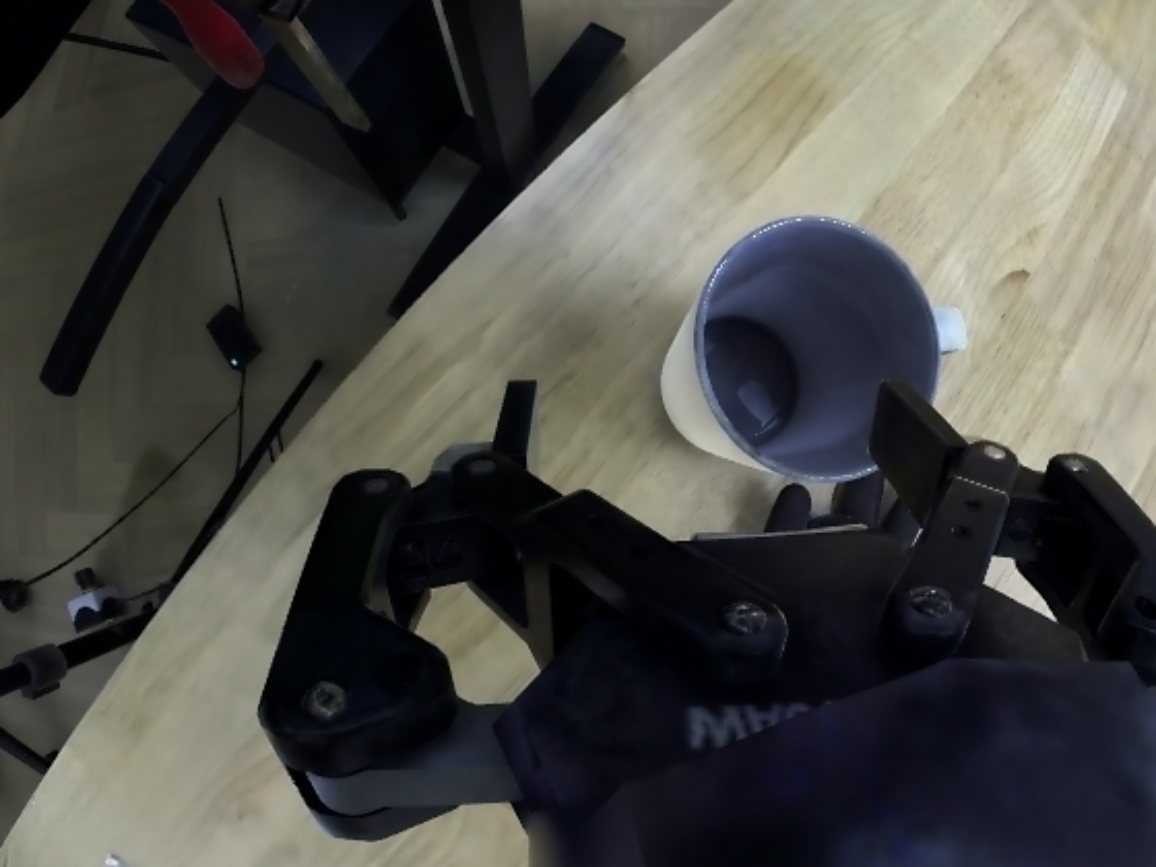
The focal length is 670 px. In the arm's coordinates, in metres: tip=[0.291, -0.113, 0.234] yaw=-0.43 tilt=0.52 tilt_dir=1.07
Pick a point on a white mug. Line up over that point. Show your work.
White mug: pixel (766, 397)
Going straight down, the gripper lands at: (641, 419)
Error right in the image ≈ 0.060 m
Error up in the image ≈ 0.009 m
Image right, in the arm's axes = (cos(yaw), sin(yaw)) = (cos(-0.43), sin(-0.43)) = (0.909, -0.417)
Image up, in the arm's axes = (-sin(yaw), cos(yaw)) = (0.417, 0.909)
Move = error right × image right + error up × image up = 0.060 × (0.909, -0.417) + 0.009 × (0.417, 0.909) = (0.058, -0.017) m
Goal = tip + move = (0.291, -0.113) + (0.058, -0.017) = (0.349, -0.130) m
Distance to move = √(0.058² + (-0.017)²) = 0.060 m
Lined up already (within 0.02 m)? 0.060 ≥ 0.02, so no
